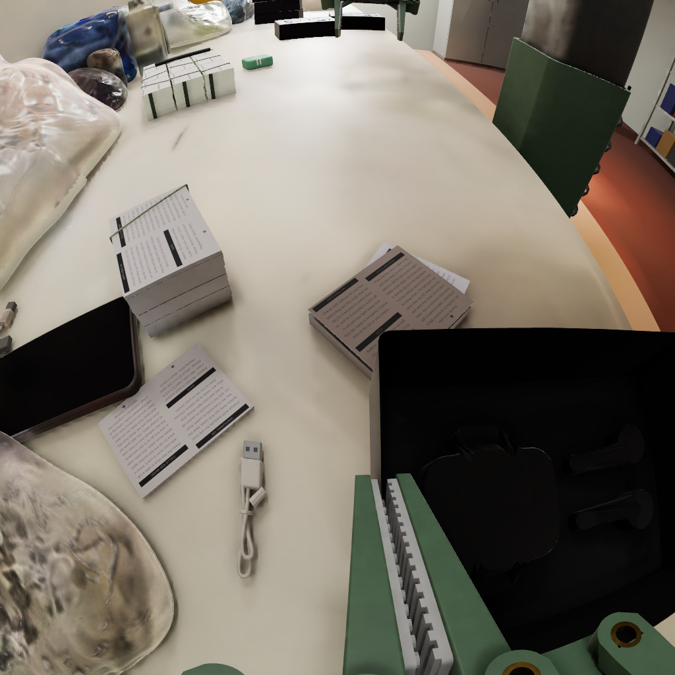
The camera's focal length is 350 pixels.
### I'm wondering how far the white cable at (252, 476) is from the bottle at (147, 38).
That's roughly 89.8 cm.

### From where this photo was taken, how far away is the bottle at (147, 38)?
I'd estimate 49.8 cm.

### Report the depth value at pixel (489, 547).
Around 10.3 cm.

### Depth to pixel (515, 173), please.
32.2 cm or so.

### Okay, the open white leaflet at (200, 404) versus pixel (426, 419): which one's closer to the camera?
That's pixel (426, 419).

